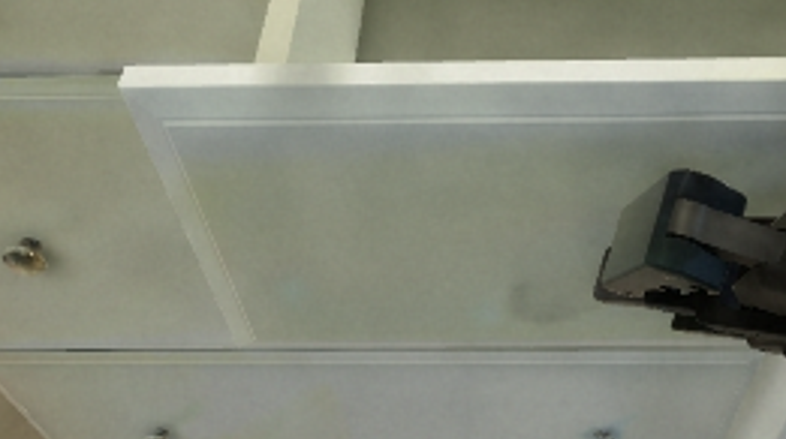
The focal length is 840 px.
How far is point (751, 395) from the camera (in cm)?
84.5
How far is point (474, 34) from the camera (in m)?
0.475
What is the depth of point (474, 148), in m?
0.287
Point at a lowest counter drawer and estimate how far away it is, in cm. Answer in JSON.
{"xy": [393, 398], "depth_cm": 83.6}
